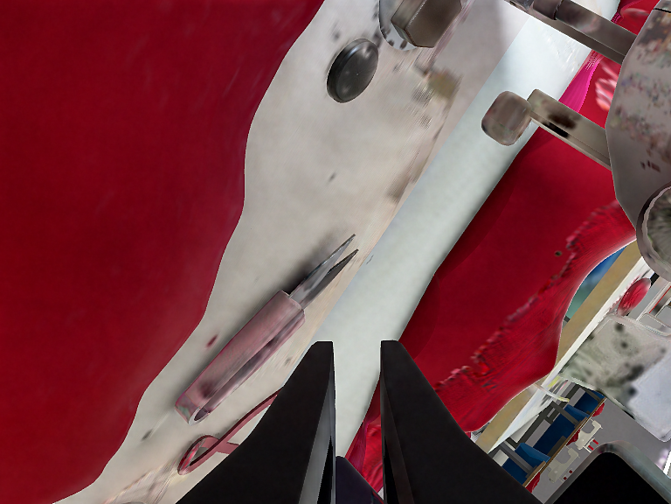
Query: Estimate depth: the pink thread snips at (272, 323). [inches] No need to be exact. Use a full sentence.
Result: The camera is separated from the pink thread snips at (272, 323) by 11 inches.
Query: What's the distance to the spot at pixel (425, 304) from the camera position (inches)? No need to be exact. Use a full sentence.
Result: The spot at pixel (425, 304) lies at roughly 18 inches from the camera.
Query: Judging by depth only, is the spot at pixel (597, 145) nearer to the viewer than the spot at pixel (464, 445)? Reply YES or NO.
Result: NO
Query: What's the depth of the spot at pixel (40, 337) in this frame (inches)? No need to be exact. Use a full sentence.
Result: The spot at pixel (40, 337) has a depth from the camera of 7 inches.
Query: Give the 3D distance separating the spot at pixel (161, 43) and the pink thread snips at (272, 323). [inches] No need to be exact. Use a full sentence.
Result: The actual distance between the spot at pixel (161, 43) and the pink thread snips at (272, 323) is close to 6 inches.
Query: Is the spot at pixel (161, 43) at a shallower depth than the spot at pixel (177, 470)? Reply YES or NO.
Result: YES
